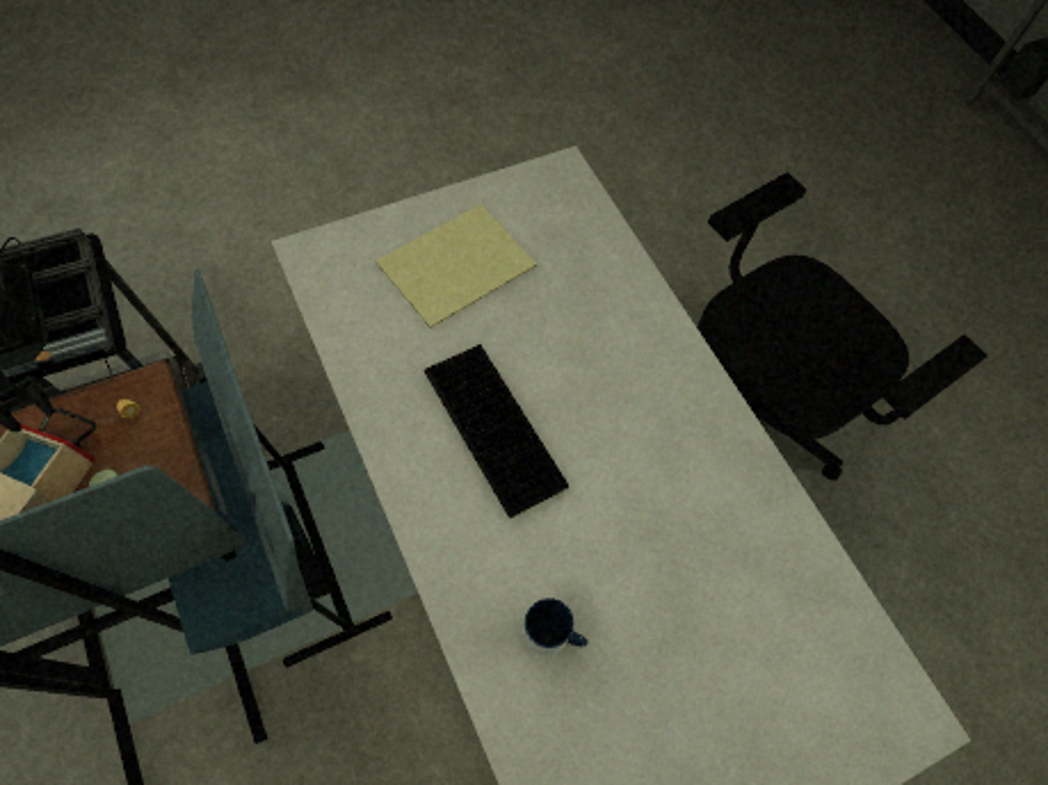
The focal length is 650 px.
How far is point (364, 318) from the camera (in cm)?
135.7
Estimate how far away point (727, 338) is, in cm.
168.2
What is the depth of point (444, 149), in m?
2.518
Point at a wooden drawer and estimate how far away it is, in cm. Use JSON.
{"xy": [71, 455], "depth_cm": 120.9}
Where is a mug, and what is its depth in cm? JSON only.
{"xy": [544, 621], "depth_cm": 113.6}
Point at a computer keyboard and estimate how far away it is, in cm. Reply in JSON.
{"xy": [485, 411], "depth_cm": 126.9}
